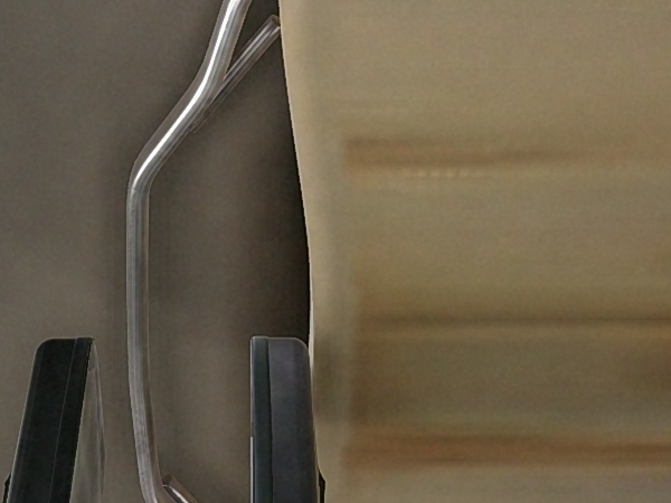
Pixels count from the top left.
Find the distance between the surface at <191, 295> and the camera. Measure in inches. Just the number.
6.5
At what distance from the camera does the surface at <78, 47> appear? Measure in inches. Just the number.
5.7
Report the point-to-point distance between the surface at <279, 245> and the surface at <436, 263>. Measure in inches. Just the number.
0.9
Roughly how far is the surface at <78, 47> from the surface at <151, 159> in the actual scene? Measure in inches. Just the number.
0.6
